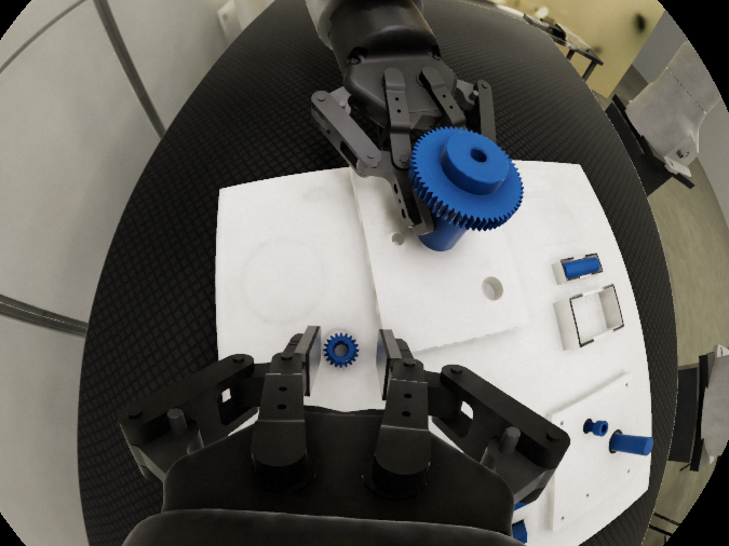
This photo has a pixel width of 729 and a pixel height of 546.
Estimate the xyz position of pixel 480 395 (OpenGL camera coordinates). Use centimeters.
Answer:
(4.0, -4.1, -8.6)

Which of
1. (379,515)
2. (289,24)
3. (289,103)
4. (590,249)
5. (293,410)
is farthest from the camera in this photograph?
(289,24)

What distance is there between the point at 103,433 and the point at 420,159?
31.7 centimetres

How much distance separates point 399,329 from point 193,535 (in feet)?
0.53

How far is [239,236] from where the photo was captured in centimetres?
20.3

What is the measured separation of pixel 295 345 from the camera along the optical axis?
0.428ft

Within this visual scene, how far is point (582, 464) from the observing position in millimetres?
148

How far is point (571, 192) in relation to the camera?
241mm

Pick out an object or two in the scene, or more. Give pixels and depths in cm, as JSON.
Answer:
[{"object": "blue peg", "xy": [620, 445], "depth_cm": 14.1}, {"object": "large blue gear", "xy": [469, 172], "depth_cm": 11.9}, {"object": "blue rod", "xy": [569, 268], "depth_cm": 19.5}, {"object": "small blue gear", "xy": [349, 342], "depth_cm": 16.3}]

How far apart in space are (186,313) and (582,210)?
37.6cm

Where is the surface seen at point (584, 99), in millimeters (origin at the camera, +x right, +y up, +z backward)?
(385, 295, -330)

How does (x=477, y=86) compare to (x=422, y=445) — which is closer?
(x=422, y=445)

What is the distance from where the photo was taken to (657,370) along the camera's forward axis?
0.619ft

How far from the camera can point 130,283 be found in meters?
0.19

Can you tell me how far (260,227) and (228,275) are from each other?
0.145 ft

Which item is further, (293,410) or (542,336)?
(542,336)

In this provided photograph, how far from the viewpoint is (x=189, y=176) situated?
0.23m

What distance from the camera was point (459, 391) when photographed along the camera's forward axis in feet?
0.30
